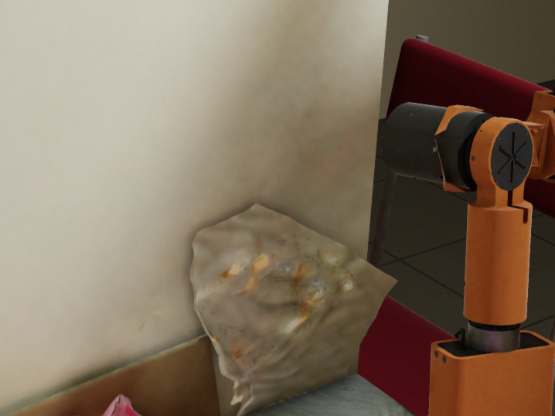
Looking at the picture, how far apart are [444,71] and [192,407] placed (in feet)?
2.69

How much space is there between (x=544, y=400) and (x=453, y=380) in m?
0.08

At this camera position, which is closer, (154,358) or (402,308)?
(154,358)

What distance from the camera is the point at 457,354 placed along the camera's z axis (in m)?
0.84

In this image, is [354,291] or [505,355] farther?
[354,291]

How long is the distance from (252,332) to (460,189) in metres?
0.33

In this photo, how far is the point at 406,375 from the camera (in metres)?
1.71

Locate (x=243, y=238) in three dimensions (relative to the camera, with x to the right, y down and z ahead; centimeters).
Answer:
(-3.0, 2.7, 108.2)

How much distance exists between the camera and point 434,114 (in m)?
0.86

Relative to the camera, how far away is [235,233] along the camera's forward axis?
1.08 meters

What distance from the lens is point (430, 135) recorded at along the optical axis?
2.773 ft

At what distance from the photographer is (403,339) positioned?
5.908ft

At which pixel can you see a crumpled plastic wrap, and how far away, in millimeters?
[295,313], 1134 millimeters

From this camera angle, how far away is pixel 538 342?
0.87m

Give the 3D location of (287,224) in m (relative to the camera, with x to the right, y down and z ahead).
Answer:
(0.009, 0.015, 1.110)

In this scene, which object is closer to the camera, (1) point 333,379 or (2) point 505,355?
(2) point 505,355

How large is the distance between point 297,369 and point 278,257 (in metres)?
0.14

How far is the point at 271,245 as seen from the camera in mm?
1105
